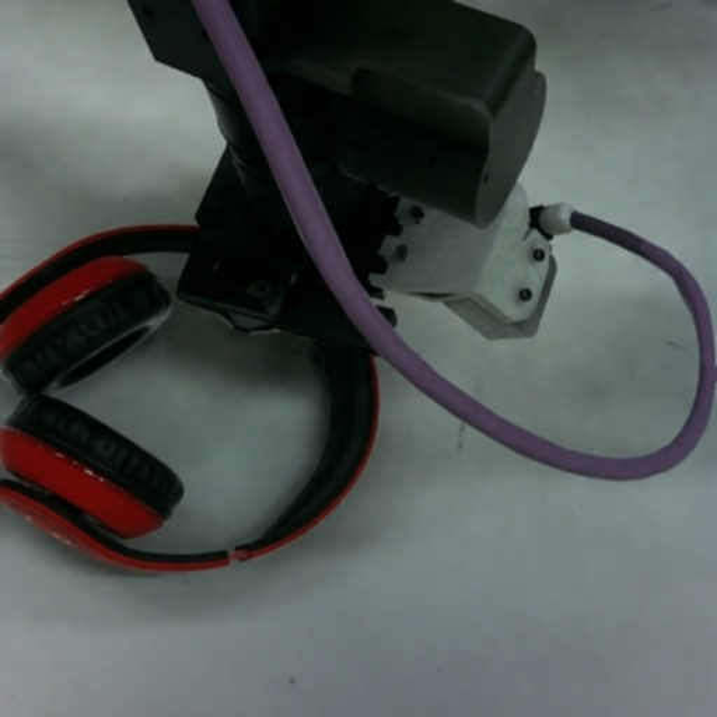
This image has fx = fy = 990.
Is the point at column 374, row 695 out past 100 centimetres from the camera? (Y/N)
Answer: N
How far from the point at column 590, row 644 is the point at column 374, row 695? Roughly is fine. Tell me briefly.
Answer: About 12 centimetres.
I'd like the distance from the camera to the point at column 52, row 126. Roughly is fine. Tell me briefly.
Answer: Estimated at 56 centimetres.
